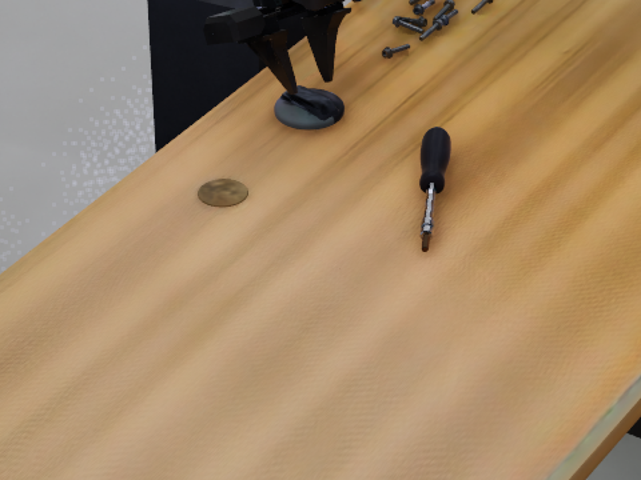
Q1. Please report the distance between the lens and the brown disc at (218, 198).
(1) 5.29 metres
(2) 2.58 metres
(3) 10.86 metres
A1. 2

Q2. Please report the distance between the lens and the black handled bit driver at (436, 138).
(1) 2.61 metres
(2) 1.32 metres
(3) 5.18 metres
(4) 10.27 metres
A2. 1

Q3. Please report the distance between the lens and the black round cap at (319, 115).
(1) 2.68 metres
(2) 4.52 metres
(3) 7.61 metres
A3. 1

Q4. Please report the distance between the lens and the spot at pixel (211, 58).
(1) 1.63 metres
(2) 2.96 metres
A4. 2

